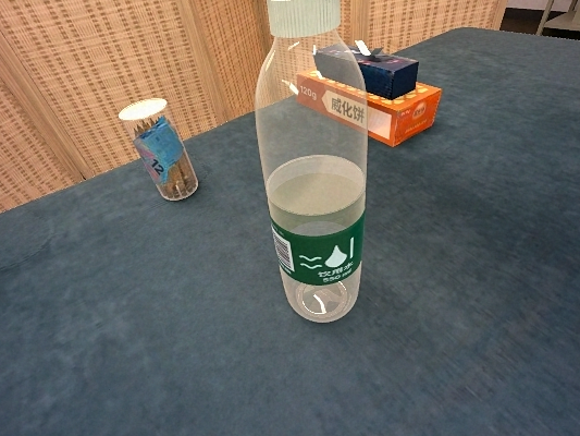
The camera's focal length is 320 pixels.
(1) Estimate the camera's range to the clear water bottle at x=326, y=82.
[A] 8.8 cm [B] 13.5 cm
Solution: B
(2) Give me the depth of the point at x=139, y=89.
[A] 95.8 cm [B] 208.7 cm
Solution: A
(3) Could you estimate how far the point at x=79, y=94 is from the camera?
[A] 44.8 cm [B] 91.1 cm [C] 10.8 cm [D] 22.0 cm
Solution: B
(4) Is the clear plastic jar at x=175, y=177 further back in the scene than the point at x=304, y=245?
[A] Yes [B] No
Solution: A
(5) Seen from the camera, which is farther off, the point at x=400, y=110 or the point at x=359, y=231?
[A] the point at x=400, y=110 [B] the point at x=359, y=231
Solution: A
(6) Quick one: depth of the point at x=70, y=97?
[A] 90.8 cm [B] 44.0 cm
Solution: A
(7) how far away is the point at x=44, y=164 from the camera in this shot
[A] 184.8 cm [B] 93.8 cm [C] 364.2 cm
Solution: B
